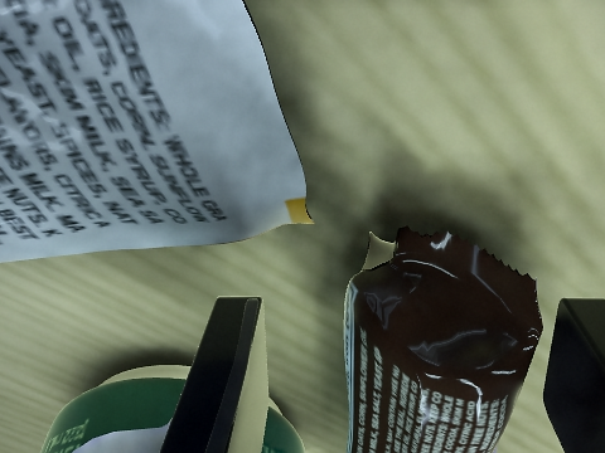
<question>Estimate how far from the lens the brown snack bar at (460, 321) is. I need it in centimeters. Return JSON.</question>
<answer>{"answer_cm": 9.1}</answer>
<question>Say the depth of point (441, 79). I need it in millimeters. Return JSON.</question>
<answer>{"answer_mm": 82}</answer>
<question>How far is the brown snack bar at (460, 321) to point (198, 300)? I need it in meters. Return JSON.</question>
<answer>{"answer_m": 0.051}</answer>
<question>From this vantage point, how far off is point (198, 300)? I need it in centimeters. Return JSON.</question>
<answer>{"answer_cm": 11.7}</answer>
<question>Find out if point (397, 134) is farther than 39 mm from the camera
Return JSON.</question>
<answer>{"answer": true}</answer>
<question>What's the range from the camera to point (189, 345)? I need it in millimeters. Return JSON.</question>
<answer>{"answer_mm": 127}</answer>
